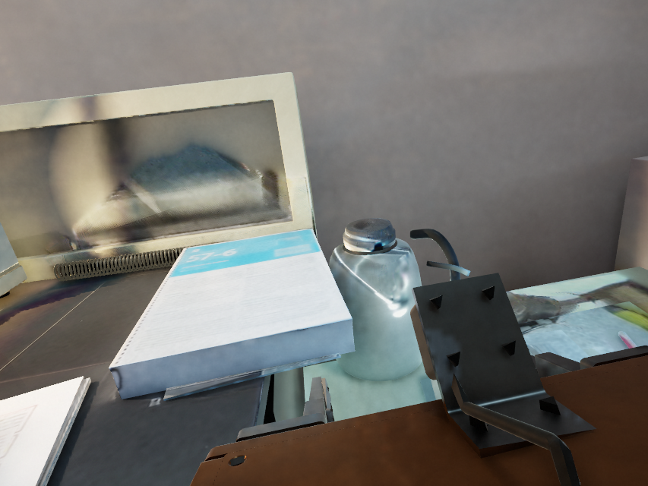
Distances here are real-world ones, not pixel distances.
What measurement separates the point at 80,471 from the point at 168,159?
1.548 feet

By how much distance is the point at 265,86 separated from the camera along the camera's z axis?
0.583m

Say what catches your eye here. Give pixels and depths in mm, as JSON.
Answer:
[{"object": "black spiral binding coils", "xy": [66, 279], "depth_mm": 628}]

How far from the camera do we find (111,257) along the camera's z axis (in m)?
0.636

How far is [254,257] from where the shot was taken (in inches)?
20.50

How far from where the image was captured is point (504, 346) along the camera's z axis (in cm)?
9.7

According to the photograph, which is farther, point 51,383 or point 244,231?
point 244,231

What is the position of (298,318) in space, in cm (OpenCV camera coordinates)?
(-2.3, 7.2, 34.9)

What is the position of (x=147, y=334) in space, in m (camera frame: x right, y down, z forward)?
(-0.168, 0.088, 0.362)

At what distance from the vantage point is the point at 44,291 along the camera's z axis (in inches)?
23.83

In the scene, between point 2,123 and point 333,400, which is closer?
point 333,400

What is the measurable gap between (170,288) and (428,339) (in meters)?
0.416

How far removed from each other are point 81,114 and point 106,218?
0.549ft

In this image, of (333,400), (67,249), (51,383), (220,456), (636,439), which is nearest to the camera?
(636,439)

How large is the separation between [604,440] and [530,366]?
24 mm

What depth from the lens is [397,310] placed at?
51.6 centimetres

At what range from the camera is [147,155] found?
0.620 metres

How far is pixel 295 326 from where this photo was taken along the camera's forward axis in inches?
13.28
